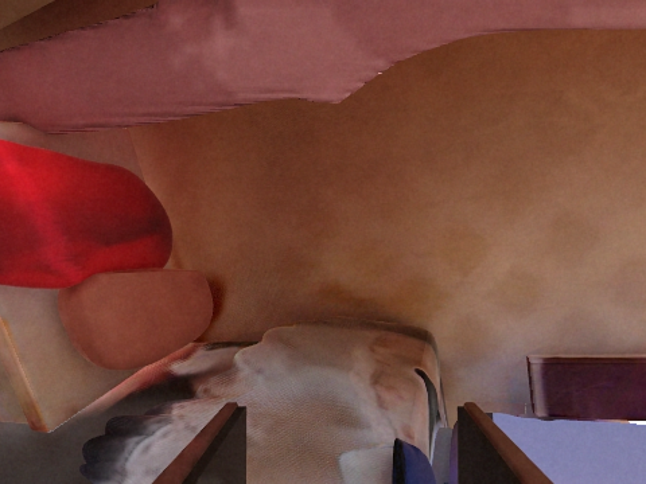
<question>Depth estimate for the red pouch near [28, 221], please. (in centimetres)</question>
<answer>31.2</answer>
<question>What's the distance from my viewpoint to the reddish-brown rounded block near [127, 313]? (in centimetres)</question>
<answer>37.6</answer>
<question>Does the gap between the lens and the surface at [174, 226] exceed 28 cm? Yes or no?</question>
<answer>Yes.</answer>
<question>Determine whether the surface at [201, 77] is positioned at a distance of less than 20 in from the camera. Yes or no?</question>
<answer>Yes.</answer>
